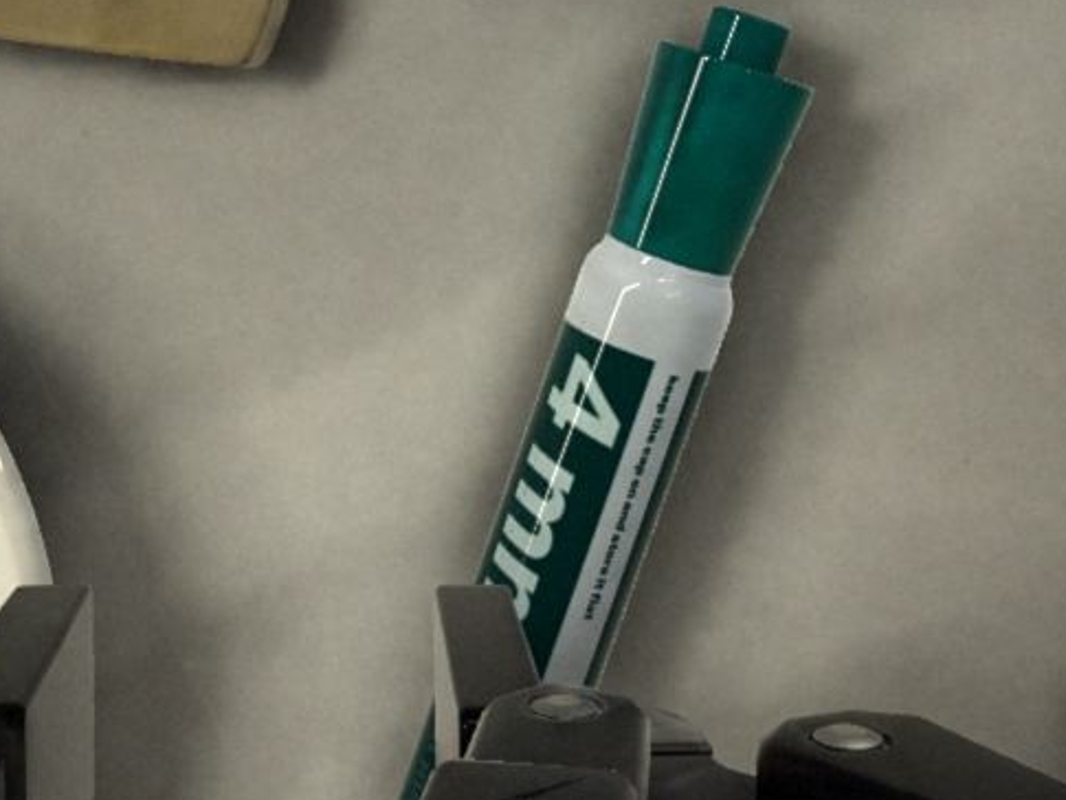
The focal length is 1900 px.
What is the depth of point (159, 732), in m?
0.240
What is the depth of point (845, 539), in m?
0.220
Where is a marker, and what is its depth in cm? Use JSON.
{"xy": [592, 379], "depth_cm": 20.7}
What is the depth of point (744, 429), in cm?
22.1
